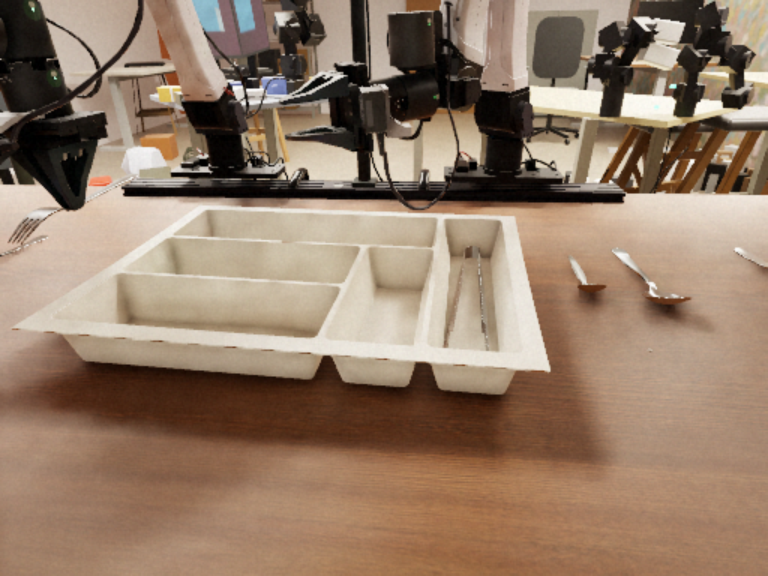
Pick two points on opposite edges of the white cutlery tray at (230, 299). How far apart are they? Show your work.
Real size ≈ 43.1 cm
Edge pixels: (79, 285), (533, 306)
Size in the image = √((533 - 79)² + (306 - 285)²) = 454 px
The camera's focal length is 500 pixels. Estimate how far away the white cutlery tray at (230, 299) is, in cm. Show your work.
Depth = focal length × real size / size in the image = 500 × 43.1 / 454 = 47.5 cm
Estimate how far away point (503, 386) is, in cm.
39.9
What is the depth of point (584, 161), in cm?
191.2
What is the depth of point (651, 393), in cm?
40.8
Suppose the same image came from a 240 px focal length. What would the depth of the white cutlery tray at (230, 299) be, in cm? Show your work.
Depth = focal length × real size / size in the image = 240 × 43.1 / 454 = 22.8 cm
